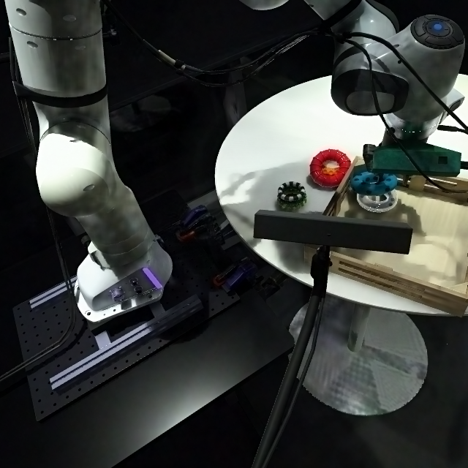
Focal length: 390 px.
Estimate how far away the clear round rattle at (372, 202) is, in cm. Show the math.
Actual size: about 7.8 cm
Edge pixels: (359, 204), (397, 199)
Apparent size = sqrt((397 - 359)^2 + (204 - 199)^2) = 38 px
Distance from the camera = focal length * actual size / apparent size = 390 * 7.8 / 38 = 80.1 cm
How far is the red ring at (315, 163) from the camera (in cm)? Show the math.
Actual size: about 9.1 cm
Edge pixels: (318, 184), (338, 150)
Apparent size = sqrt((338 - 318)^2 + (184 - 150)^2) = 39 px
Distance from the camera = focal length * actual size / apparent size = 390 * 9.1 / 39 = 91.0 cm
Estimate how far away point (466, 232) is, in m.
0.765
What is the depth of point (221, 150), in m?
1.067
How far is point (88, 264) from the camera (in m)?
0.793
